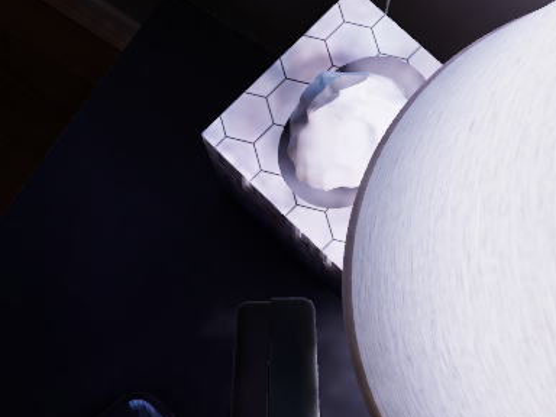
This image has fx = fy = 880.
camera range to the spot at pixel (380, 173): 0.301m
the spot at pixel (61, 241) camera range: 0.566m
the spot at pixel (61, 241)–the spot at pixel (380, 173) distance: 0.319m
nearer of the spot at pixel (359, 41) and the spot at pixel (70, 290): the spot at pixel (359, 41)
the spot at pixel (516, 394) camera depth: 0.192m
